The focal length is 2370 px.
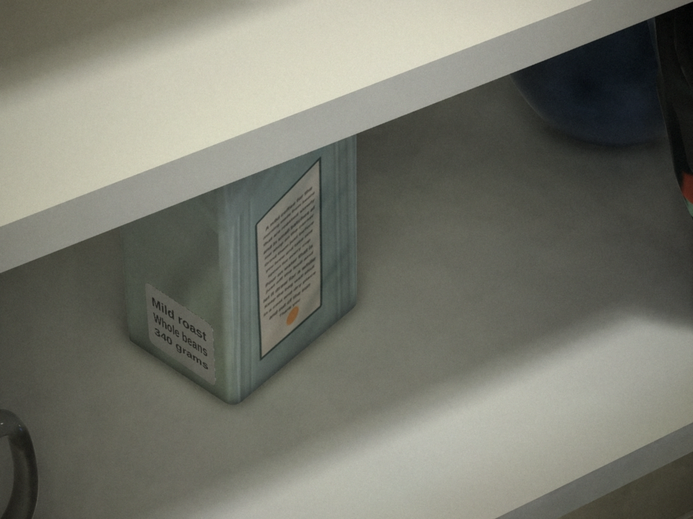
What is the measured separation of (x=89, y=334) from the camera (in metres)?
1.04

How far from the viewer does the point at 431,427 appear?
39.22 inches

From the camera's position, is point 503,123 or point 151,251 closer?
point 151,251

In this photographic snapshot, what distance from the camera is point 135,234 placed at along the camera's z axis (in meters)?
0.99

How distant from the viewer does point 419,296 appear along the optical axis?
1.06 metres

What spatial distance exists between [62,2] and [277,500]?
0.24 metres

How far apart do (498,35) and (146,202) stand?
5.56 inches

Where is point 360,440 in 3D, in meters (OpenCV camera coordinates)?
(0.006, 0.076, 0.990)

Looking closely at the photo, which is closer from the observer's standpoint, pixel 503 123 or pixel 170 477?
pixel 170 477

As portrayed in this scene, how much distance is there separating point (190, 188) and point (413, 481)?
234mm

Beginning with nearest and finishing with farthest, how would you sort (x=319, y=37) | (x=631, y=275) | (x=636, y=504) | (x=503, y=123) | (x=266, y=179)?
(x=319, y=37)
(x=266, y=179)
(x=631, y=275)
(x=503, y=123)
(x=636, y=504)

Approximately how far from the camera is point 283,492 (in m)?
0.97

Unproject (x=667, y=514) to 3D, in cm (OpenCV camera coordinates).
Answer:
(21.6, 17.2, 159.0)

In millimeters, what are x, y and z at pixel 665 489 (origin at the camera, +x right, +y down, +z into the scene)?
(211, 153, 1571)

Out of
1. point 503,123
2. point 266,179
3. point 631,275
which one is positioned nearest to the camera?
point 266,179

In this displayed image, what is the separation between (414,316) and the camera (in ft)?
3.44

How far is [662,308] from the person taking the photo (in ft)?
3.45

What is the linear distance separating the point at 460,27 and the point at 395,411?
228mm

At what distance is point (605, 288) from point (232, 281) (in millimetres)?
190

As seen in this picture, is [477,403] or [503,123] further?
[503,123]

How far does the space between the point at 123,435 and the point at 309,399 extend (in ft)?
0.26

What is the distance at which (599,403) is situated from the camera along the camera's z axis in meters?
1.01

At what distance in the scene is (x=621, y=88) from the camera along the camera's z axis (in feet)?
3.58
